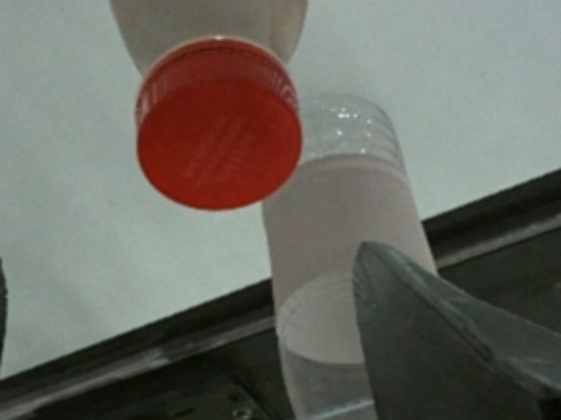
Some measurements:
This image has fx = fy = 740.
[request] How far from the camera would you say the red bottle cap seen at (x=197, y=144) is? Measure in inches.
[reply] roughly 6.8 inches
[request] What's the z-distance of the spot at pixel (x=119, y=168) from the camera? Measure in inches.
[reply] roughly 14.4 inches
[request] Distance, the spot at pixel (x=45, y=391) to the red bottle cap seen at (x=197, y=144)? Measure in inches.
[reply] roughly 15.4 inches
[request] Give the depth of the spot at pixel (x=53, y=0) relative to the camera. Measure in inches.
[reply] roughly 11.9 inches
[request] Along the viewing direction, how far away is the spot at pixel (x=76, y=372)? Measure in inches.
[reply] roughly 20.2 inches
